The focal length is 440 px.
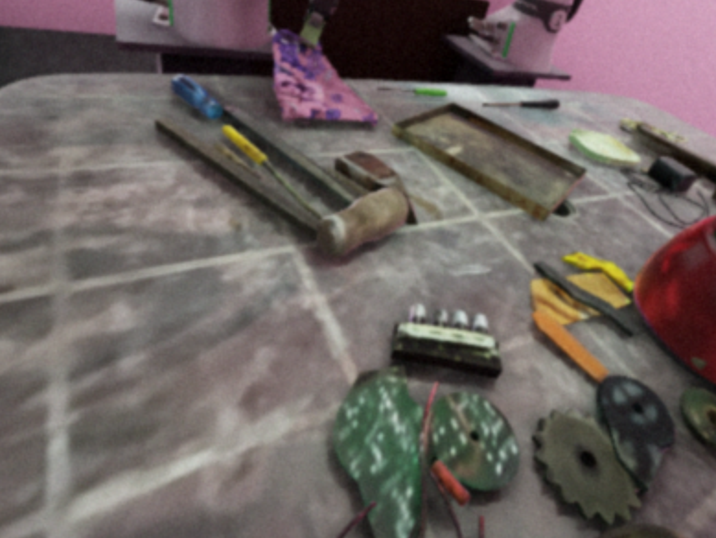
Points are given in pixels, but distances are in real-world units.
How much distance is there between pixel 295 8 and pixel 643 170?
2.336 feet

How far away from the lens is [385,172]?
0.439 meters

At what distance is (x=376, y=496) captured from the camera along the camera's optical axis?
23.8 cm

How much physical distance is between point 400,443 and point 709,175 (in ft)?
2.237

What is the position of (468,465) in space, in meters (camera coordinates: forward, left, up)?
(0.254, -0.063, -0.106)

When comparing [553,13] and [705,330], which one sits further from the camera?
[553,13]

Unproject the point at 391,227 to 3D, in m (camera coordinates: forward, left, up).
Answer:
(0.379, -0.031, 0.038)

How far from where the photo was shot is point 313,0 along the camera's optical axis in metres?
0.518

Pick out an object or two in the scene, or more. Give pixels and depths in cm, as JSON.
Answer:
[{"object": "pink patterned cloth", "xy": [306, 76], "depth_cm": 53.3}, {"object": "dark grey bent strip", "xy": [571, 290], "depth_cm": 37.0}, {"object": "hammer", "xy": [381, 216], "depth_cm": 36.8}, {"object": "shallow metal tray", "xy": [490, 153], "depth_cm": 56.0}, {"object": "green circuit board", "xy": [381, 467], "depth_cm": 24.8}, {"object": "sprocket", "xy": [575, 439], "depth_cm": 27.5}]

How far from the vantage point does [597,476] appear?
260 millimetres

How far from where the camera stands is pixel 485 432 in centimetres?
26.8

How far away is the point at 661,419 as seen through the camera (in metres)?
0.294

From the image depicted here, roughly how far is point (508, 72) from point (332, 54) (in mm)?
389

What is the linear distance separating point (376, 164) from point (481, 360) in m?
0.235

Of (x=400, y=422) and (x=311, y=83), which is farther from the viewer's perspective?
(x=311, y=83)

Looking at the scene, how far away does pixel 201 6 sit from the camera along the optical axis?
0.603m

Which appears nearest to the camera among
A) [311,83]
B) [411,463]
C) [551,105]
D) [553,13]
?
[411,463]

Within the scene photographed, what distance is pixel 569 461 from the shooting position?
0.265 meters
